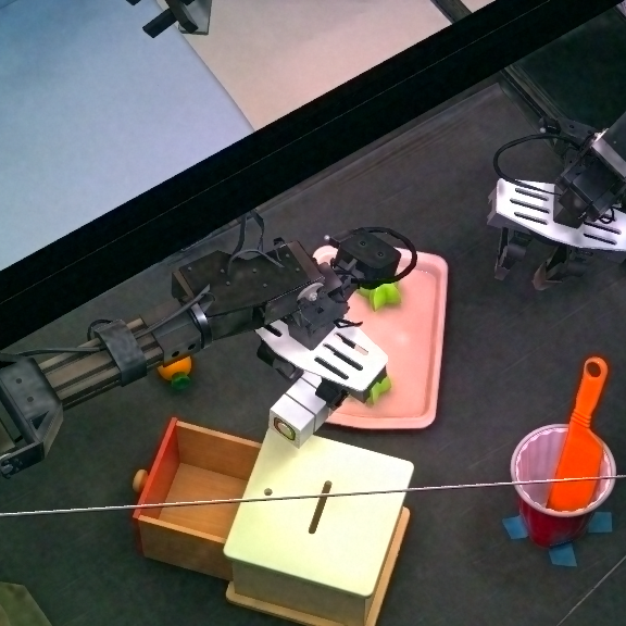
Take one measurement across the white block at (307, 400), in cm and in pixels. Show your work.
True span ≈ 4.9 cm
Endpoints: (294, 382), (323, 422)
Apparent span = √((323 - 294)² + (422 - 382)²) = 49 px
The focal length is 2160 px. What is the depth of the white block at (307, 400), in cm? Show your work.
Distance = focal length · true span / apparent span = 2160 · 4.9 / 49 = 216.0 cm
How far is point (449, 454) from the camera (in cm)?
224.8
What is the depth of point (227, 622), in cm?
214.1
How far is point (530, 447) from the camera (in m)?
2.146
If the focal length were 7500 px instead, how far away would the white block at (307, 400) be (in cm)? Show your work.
Distance = focal length · true span / apparent span = 7500 · 4.9 / 49 = 750.0 cm
